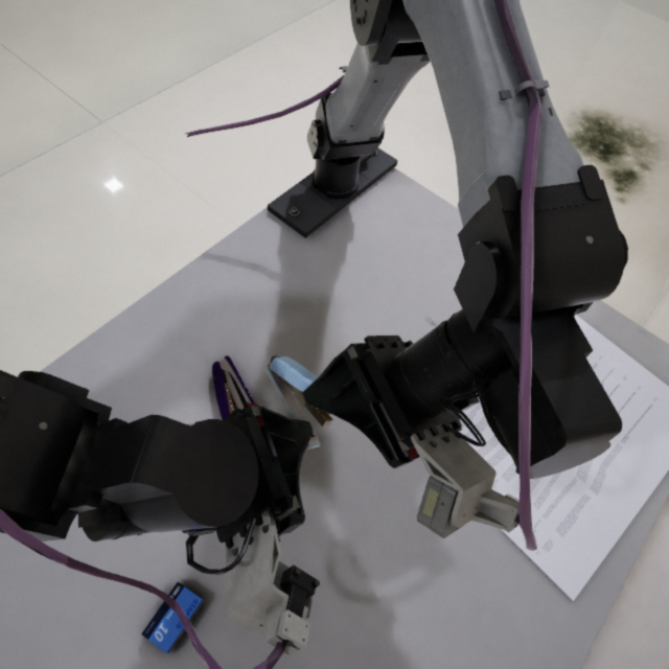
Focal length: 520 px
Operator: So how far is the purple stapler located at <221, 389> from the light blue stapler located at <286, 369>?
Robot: 12.1 cm.
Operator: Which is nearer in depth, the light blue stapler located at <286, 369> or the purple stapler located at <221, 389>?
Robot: The light blue stapler.
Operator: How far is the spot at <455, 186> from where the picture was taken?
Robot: 186.6 cm.
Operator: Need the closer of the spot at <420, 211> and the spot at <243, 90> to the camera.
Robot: The spot at <420, 211>.
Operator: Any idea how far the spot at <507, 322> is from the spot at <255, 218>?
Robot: 49.0 cm.
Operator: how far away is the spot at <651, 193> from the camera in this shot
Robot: 192.8 cm.
